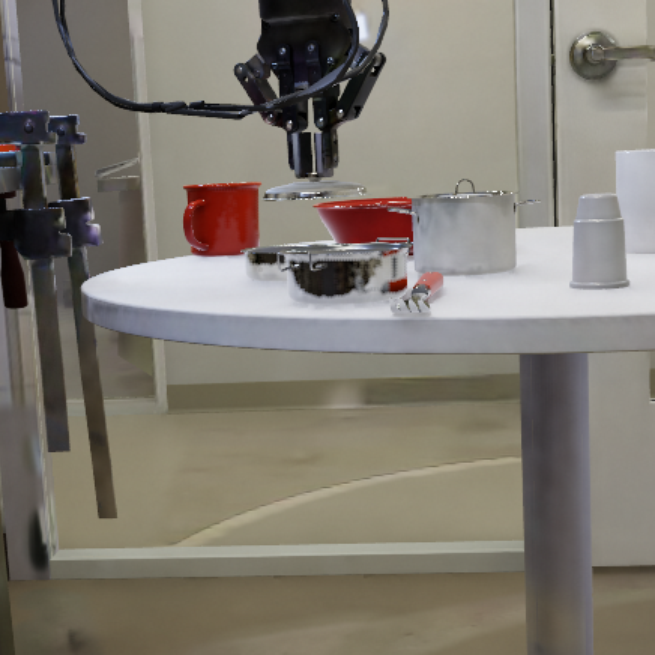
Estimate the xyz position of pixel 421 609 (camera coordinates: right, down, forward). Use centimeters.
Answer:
(17.5, 52.5, 245.1)

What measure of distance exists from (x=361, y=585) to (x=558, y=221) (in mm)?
809

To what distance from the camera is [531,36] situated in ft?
8.215

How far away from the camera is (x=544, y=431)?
1290 millimetres

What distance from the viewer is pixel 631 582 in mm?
2556

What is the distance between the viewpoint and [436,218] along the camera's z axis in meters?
1.133

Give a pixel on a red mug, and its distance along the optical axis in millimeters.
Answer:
[211,214], 1486 millimeters

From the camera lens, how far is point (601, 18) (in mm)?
2491

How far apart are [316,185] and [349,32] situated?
0.123m

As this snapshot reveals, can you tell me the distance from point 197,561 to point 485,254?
1698 mm

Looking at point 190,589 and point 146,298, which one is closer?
point 146,298

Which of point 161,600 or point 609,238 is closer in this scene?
point 609,238

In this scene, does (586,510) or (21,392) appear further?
(21,392)

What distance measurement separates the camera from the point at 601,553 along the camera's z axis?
8.610ft

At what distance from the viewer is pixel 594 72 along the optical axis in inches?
98.11

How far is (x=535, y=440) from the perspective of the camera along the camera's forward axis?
1297mm

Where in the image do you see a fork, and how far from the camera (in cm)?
(424, 290), 95.1 cm

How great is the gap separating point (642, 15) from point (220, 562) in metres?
1.348

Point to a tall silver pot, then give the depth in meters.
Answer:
(445,233), 1.131 meters

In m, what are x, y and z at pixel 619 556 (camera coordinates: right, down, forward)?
(0.579, 0.454, 2.623)

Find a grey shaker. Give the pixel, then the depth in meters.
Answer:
(598, 259), 0.982 meters

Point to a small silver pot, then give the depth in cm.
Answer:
(377,280), 96.0 cm
